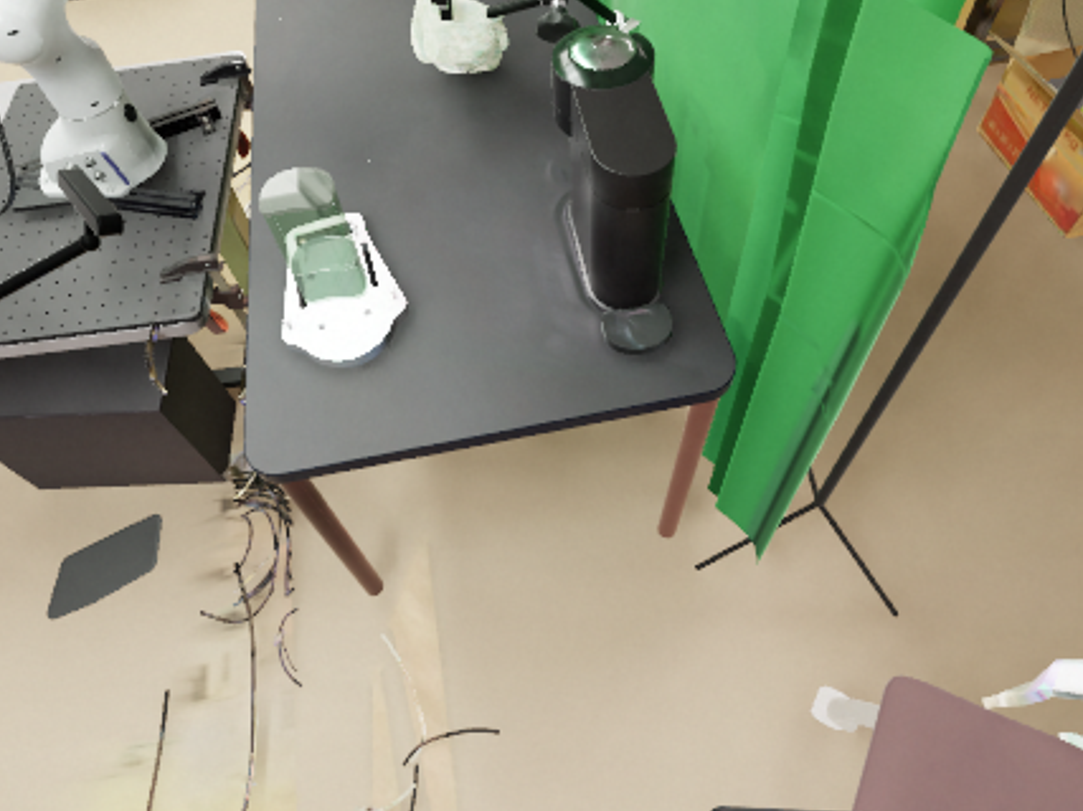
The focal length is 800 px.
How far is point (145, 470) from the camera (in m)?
1.814
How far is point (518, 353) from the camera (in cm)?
115.0
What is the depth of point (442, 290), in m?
1.230
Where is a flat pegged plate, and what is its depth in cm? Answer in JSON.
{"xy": [371, 325], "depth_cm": 117.6}
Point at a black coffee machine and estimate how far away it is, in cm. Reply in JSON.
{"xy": [612, 155], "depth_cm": 95.5}
